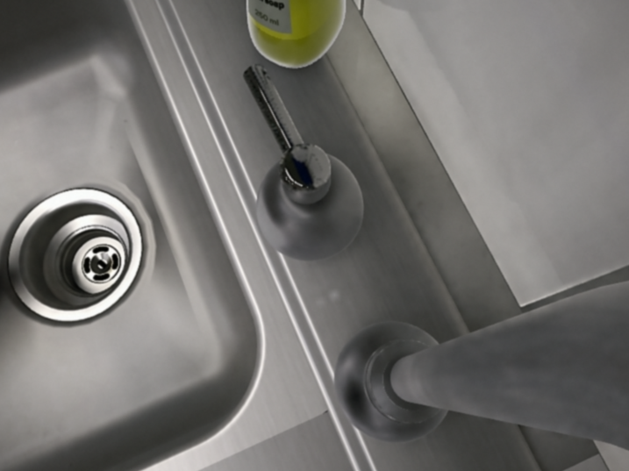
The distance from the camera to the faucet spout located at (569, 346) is 5.5cm.
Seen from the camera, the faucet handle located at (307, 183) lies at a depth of 23.7cm.
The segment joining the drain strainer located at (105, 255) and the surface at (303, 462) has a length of 30.6cm.
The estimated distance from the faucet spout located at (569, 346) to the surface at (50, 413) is 43.5cm.
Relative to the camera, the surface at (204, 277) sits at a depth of 42.5cm.
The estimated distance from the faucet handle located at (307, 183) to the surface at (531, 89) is 9.6cm.
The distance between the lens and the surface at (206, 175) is 32.0cm.
